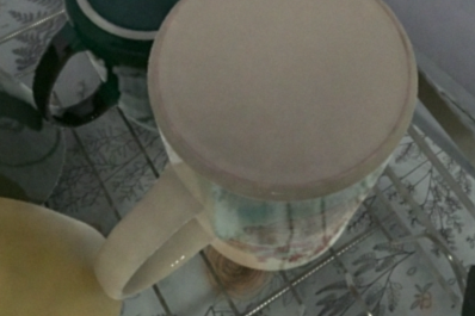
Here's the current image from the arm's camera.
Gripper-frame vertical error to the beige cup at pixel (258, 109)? 2.5 cm up.
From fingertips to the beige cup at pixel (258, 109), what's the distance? Approximately 5.3 cm.
